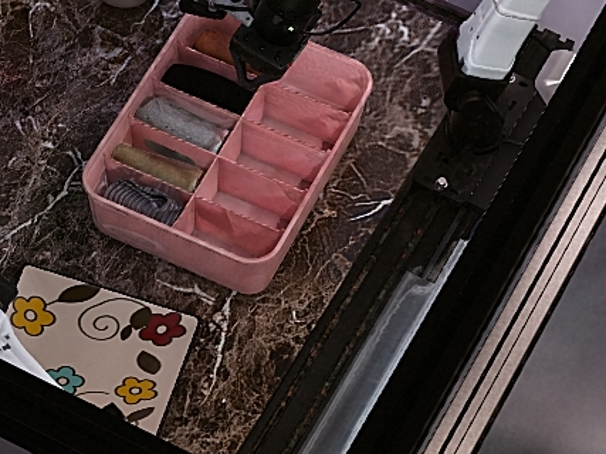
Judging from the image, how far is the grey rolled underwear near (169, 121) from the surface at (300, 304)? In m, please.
About 0.26 m.
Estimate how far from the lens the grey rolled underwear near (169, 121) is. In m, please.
About 2.39 m.
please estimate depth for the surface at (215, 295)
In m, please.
About 2.34 m.
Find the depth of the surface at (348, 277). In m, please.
About 2.36 m.
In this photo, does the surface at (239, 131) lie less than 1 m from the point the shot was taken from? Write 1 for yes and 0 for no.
0
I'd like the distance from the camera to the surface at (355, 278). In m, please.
About 2.36 m.
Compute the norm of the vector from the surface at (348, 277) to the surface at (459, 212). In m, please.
About 0.16 m.
